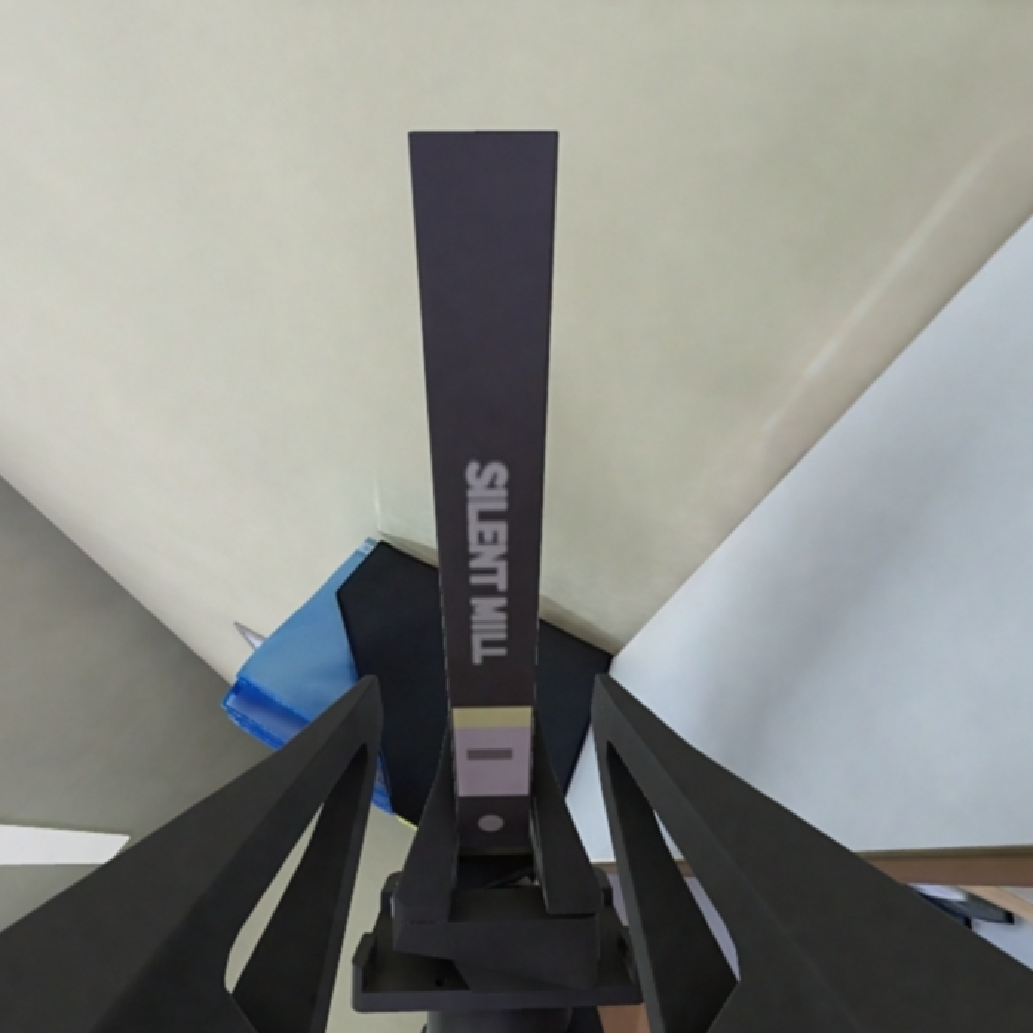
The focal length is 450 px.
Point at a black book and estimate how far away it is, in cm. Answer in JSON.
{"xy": [475, 183], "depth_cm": 8.2}
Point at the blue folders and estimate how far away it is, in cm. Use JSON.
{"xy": [302, 687], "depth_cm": 45.6}
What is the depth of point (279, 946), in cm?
7.7
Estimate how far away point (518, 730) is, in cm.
14.5
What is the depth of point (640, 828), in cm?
8.8
